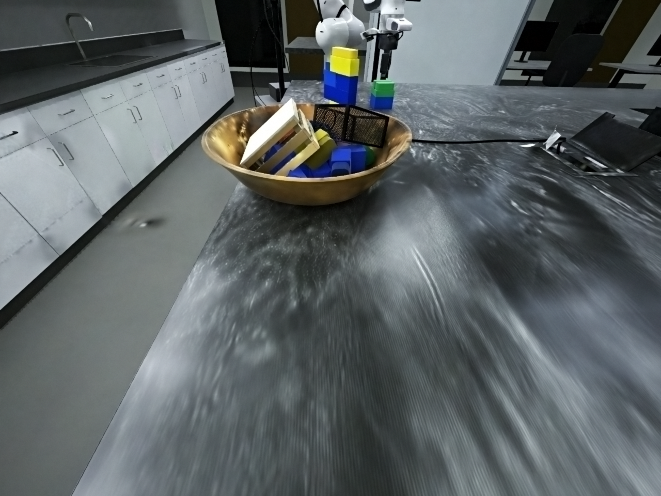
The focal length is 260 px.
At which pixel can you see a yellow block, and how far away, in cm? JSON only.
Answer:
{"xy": [344, 64], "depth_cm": 71.6}

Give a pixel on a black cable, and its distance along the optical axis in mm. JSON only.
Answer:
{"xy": [550, 140], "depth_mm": 596}

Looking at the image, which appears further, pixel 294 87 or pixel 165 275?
pixel 165 275

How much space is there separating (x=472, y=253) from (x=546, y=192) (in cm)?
27.6

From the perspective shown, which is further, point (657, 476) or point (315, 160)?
point (315, 160)

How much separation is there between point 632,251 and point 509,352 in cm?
30.2

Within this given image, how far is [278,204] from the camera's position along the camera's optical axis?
1.446 ft

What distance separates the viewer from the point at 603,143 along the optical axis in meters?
0.635

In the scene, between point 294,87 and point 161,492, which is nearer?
point 161,492

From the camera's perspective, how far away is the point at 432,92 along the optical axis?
1112 millimetres

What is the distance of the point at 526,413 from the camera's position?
0.713 feet

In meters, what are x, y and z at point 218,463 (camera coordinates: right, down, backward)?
(-0.082, 0.157, -0.188)

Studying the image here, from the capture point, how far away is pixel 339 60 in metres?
0.725

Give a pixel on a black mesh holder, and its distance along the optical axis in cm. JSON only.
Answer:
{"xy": [346, 108], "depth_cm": 43.7}

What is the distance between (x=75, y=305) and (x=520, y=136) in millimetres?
2141

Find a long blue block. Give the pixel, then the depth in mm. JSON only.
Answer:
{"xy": [330, 91], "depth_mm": 804}

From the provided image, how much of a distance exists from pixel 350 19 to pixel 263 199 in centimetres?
117.4

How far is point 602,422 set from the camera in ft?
0.703

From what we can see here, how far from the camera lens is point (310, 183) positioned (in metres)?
0.338

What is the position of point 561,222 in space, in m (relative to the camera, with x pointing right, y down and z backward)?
(0.378, -0.041, -0.422)

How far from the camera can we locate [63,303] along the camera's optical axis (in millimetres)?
1420
